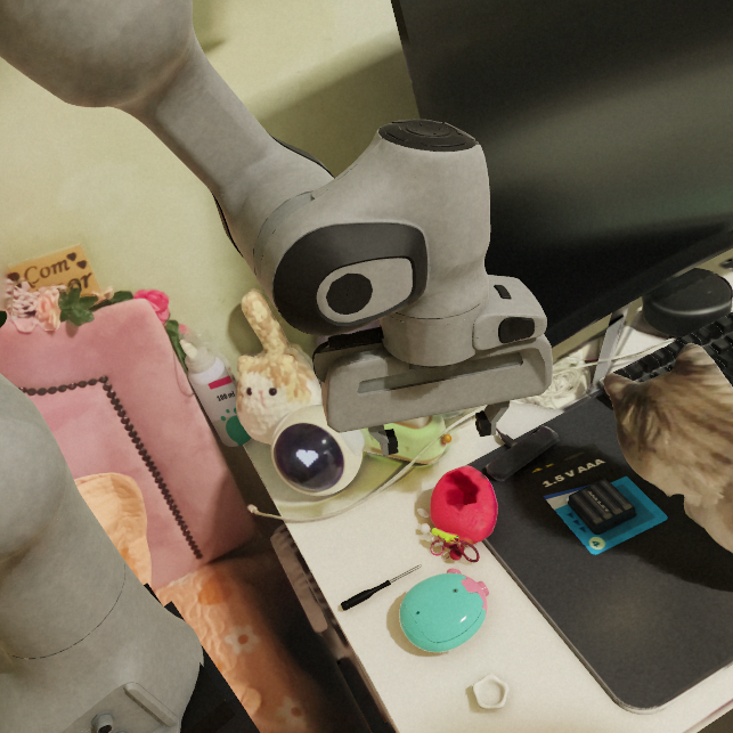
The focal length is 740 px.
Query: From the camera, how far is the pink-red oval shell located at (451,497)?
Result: Close to 74.4 centimetres.
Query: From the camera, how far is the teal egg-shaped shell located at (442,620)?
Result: Estimated at 65.2 centimetres.
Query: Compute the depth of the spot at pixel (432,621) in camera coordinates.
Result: Depth: 65.3 centimetres.
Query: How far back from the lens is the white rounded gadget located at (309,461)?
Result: Estimated at 77.7 centimetres.
